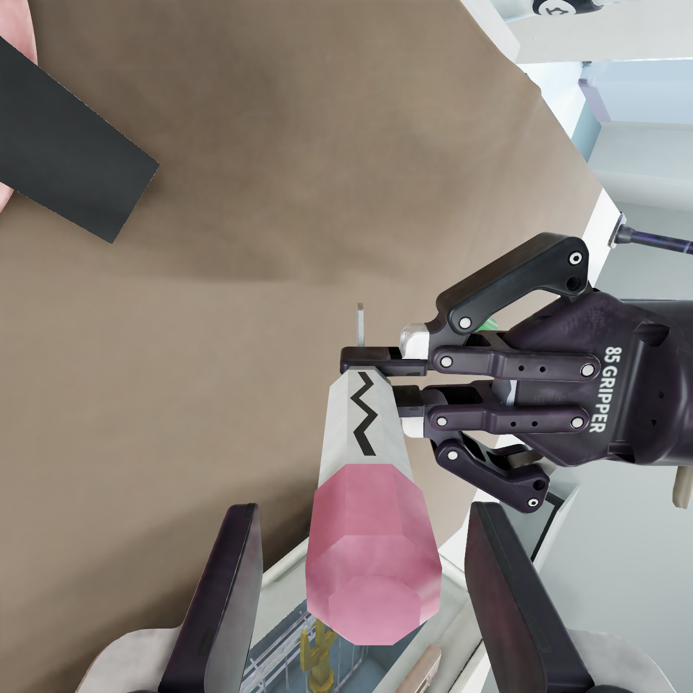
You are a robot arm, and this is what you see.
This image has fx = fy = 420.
Comparing the pommel at pixel (361, 545) with point (488, 283), the object at greater depth is point (488, 283).
Of the two, point (492, 66) and point (345, 482), the one nearest the camera is point (345, 482).
From where the picture was taken, point (430, 525) is about 96 millimeters away.
